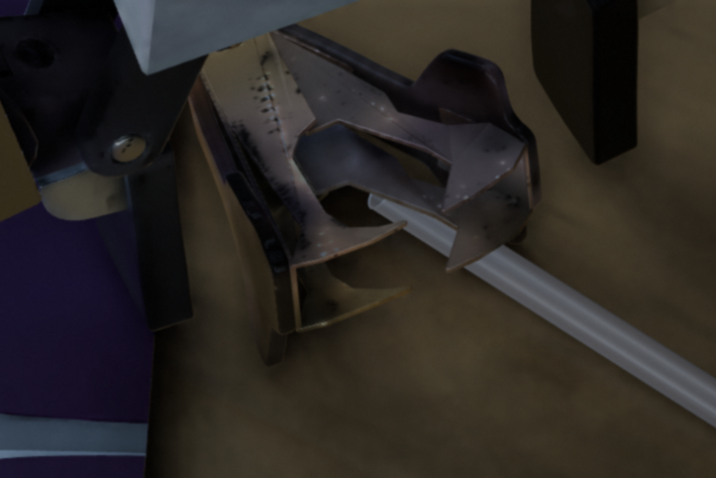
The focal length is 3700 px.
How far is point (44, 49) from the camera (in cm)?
48.7
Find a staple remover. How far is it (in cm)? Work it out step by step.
Pixel: (283, 134)
Edges: (226, 215), (514, 113)
Apparent span = √((514 - 226)² + (215 - 113)²) = 306 px
Real span ≈ 4.3 cm
Depth = focal length × real span / apparent span = 3700 × 4.3 / 306 = 52.0 cm
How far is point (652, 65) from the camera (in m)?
0.560
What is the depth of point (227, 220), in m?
0.544
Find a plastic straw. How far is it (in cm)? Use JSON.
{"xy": [693, 398], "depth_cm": 51.7}
